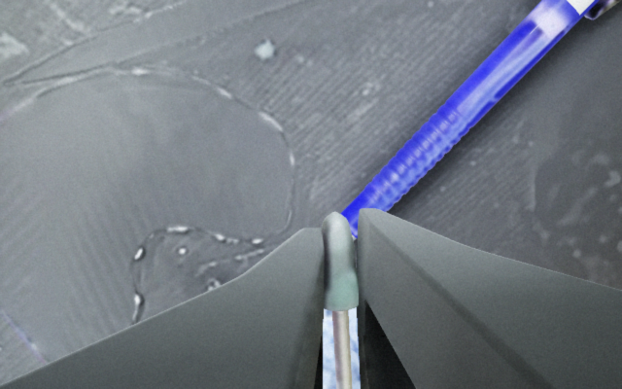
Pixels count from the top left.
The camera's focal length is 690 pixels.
<question>Check whether the distance from the camera to the surface at (114, 266) is below 400 mm. Yes or no?</question>
<answer>yes</answer>
<question>Tell me how far into the scene the blue mechanical pencil at (447, 128) sits, measured from the camera. Measure in millimetres.</question>
<answer>approx. 143 mm</answer>
<question>What's the camera depth reading for the surface at (240, 83)? Measure in millimetres.</question>
<answer>approx. 146 mm</answer>
<question>What's the 3D distance the blue mechanical pencil at (447, 128) to the surface at (38, 215)? Measure in millimetres.</question>
<answer>approx. 91 mm</answer>
<question>What's the distance from my viewpoint to the surface at (222, 114)? Measure in millimetres.</question>
<answer>approx. 148 mm</answer>
<question>Tell me if the surface at (92, 159) is nearer to the camera than 400 mm. Yes or no?</question>
<answer>yes</answer>
